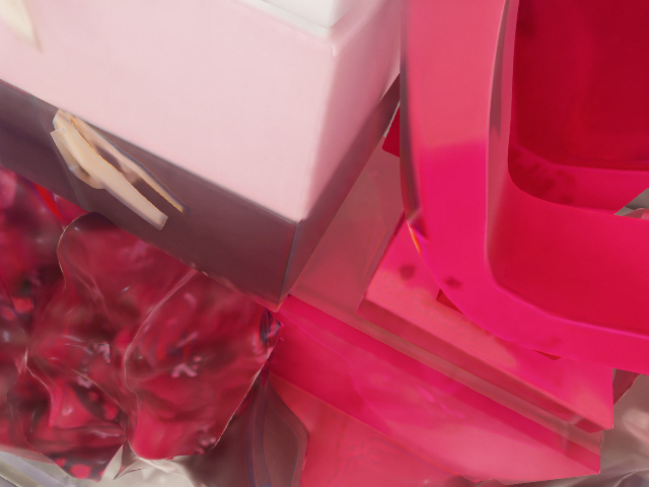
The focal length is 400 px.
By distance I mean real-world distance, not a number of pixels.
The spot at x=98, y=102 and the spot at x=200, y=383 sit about 0.160 metres from each other.
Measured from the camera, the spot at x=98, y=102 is 0.145 metres away.
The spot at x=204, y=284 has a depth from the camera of 0.240 metres.
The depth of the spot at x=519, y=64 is 0.260 metres.
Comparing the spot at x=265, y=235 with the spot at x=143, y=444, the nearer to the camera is the spot at x=265, y=235.
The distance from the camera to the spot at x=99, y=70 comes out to 0.132 metres.
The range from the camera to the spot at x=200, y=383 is 0.233 metres.
